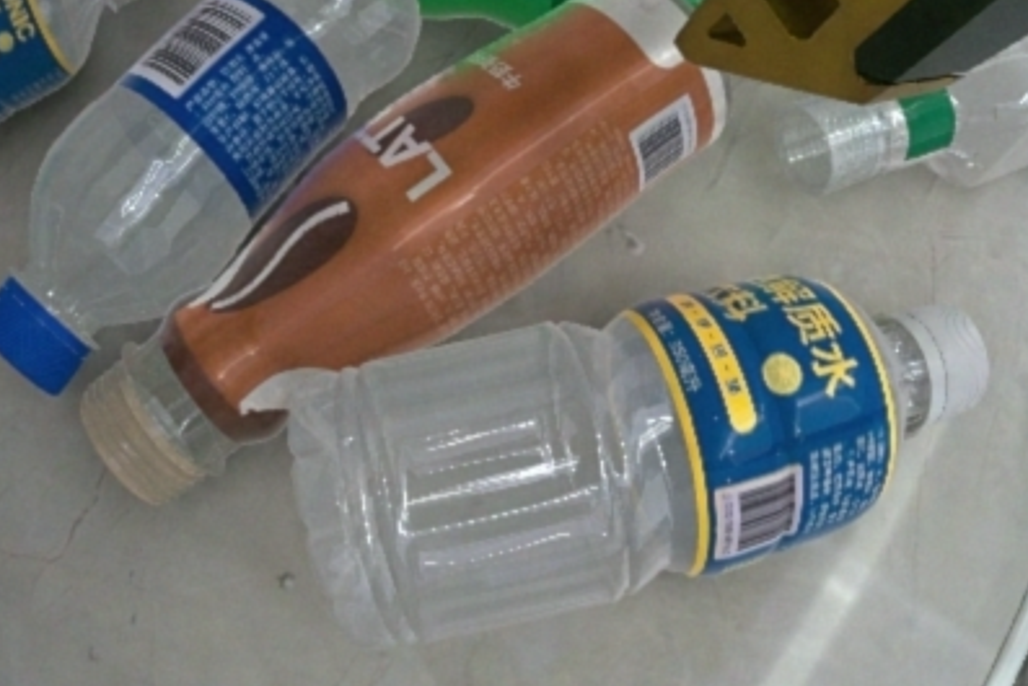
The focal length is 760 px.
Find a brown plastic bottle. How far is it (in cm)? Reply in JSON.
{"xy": [423, 187], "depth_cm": 16.2}
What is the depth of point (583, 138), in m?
0.175
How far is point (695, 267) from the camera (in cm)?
22.8
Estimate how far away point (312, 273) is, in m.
0.157
